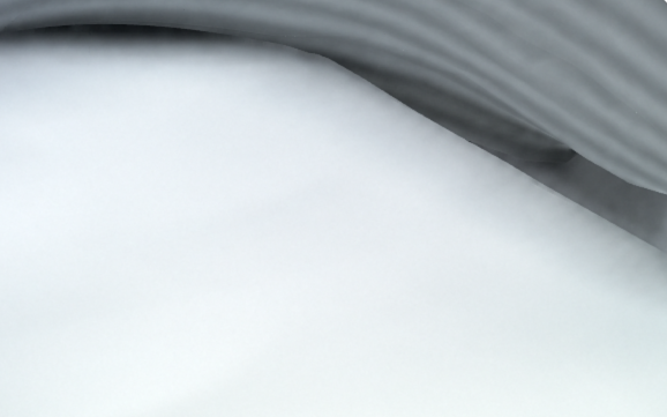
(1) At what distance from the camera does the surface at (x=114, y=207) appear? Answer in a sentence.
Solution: From the lens, the surface at (x=114, y=207) is about 16.6 in away.
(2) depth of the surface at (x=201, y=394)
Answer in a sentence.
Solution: From the lens, the surface at (x=201, y=394) is about 16.3 in away.
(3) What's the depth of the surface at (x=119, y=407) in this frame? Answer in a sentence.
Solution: From the lens, the surface at (x=119, y=407) is about 15.7 in away.
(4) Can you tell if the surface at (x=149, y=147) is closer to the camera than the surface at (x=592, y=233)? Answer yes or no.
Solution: yes
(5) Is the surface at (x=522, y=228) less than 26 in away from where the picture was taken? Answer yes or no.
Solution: yes
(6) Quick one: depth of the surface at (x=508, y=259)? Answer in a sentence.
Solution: The depth of the surface at (x=508, y=259) is 19.3 in.
